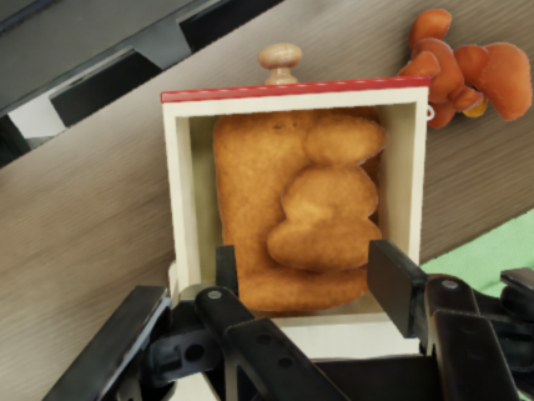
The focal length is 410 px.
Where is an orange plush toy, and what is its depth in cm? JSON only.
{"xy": [512, 89], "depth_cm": 22.7}
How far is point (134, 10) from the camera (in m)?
0.247
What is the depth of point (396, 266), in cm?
13.8
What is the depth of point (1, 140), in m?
0.313
